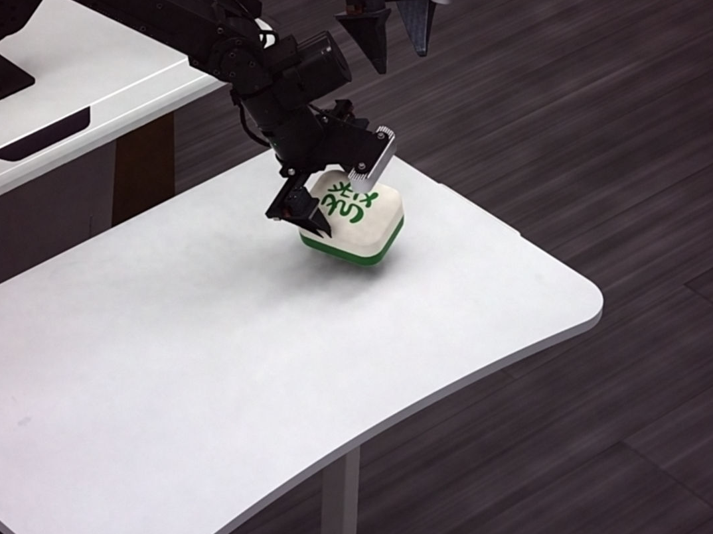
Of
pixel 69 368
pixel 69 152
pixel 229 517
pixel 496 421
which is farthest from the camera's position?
pixel 496 421

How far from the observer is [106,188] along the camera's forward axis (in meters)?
3.133

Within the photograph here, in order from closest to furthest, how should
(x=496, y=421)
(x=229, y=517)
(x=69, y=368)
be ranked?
1. (x=229, y=517)
2. (x=69, y=368)
3. (x=496, y=421)

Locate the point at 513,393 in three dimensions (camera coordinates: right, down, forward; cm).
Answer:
(22.8, 18.3, 366.8)

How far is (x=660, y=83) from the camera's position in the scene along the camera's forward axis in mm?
4323

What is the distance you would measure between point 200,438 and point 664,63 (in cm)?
199.4

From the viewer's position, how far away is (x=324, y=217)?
2741mm

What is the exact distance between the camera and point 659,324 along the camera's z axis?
3.803 m

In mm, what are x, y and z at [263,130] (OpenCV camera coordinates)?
(-99, -145, 2691)

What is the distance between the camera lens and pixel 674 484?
3524 millimetres

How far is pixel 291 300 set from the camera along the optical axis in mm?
2760

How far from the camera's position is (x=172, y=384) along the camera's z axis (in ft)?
8.673

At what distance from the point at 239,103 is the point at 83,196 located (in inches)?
18.75

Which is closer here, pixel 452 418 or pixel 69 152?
pixel 69 152

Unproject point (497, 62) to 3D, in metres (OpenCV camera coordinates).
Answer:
(0.243, -0.353, 4.358)

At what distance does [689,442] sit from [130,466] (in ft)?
4.153

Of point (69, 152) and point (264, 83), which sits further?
point (69, 152)

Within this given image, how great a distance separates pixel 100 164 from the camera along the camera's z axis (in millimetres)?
3102

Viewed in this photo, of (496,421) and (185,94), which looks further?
(496,421)

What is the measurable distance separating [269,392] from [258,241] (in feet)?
0.854

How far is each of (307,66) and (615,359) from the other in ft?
4.016

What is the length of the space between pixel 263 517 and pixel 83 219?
55.4cm

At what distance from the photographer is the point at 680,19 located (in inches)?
176.61
